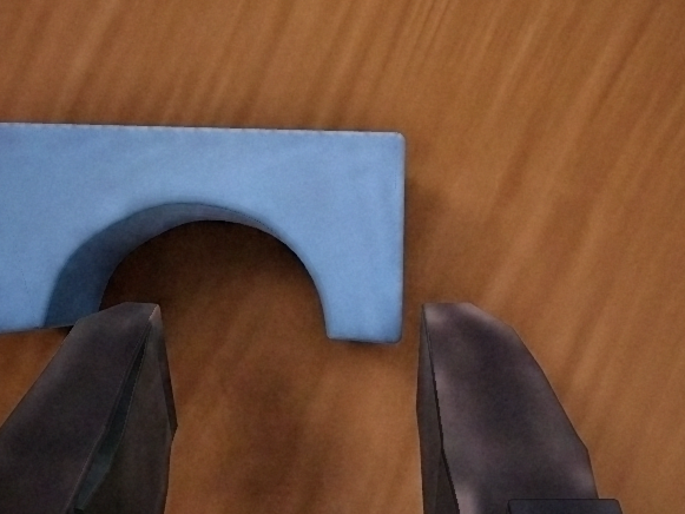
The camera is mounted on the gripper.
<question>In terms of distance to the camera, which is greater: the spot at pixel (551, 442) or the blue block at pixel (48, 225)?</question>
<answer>blue block at pixel (48, 225)</answer>
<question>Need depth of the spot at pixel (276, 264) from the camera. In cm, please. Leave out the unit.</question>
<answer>15.0</answer>
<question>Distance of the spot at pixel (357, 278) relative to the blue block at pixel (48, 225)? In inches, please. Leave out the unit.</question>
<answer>1.8</answer>
